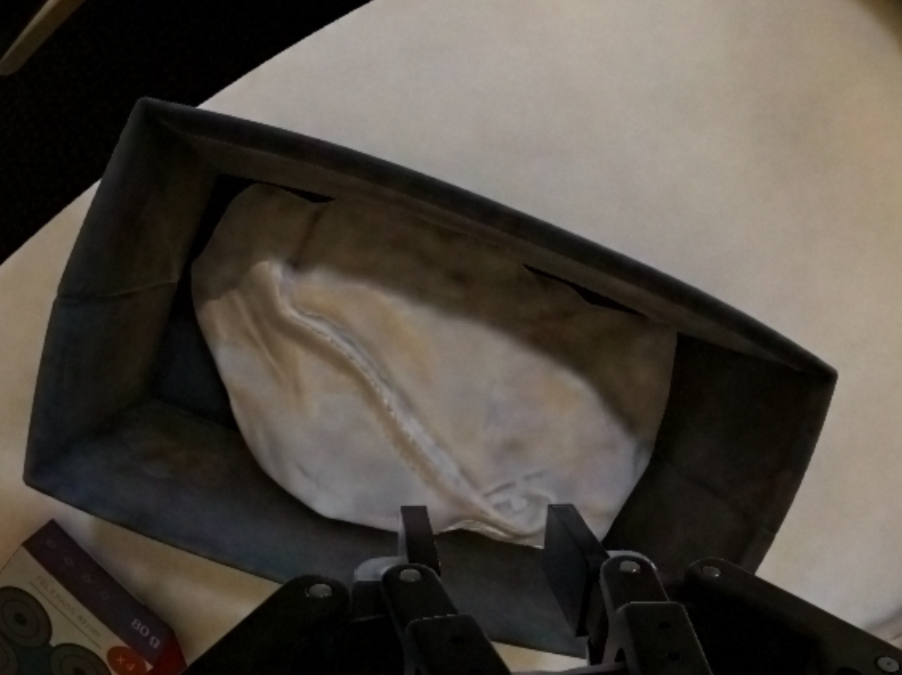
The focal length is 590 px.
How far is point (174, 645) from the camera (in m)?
0.342
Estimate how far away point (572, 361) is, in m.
0.254
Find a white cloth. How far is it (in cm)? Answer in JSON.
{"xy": [337, 386], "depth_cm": 26.2}
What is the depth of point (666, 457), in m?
0.289
